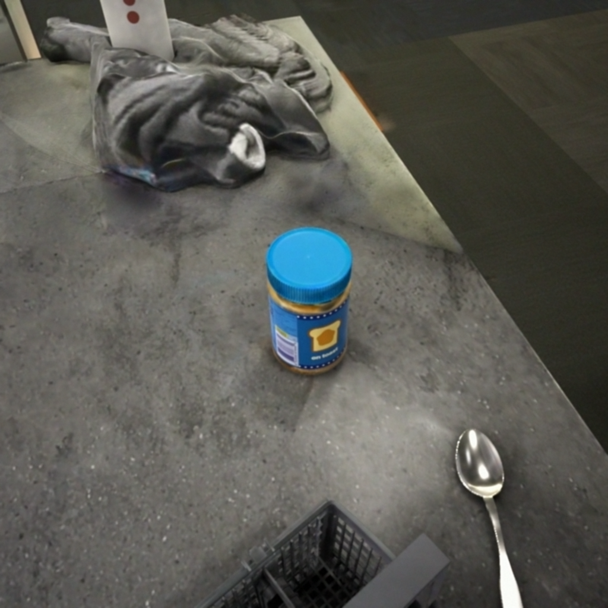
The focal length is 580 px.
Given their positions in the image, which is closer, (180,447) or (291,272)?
(291,272)

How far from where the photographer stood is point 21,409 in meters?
0.541

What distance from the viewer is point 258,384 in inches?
21.87

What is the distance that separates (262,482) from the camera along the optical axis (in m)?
0.493

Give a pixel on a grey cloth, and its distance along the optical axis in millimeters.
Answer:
(174,119), 746 millimeters

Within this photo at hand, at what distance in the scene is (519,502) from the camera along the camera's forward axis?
0.480 m

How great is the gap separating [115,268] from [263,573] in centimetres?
41.2

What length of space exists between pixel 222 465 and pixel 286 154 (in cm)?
44.3

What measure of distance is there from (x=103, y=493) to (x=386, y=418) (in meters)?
0.255

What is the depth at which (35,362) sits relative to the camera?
57.5 centimetres

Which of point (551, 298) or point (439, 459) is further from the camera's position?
point (551, 298)

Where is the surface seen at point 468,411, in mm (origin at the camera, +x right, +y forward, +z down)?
(152, 534, 100)

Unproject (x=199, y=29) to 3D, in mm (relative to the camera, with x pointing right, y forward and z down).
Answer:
(-182, 1009, -480)

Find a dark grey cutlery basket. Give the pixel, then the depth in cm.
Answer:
(417, 576), 24.8 cm

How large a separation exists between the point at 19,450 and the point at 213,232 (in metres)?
0.315

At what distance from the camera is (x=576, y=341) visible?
1.762m

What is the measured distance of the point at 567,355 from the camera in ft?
5.668

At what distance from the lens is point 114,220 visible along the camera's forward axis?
707 millimetres

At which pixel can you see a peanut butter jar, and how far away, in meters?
[294,339], 0.516 meters

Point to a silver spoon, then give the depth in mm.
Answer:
(484, 460), 500 mm

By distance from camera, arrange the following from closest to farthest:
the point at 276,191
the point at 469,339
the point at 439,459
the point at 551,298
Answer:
the point at 439,459, the point at 469,339, the point at 276,191, the point at 551,298
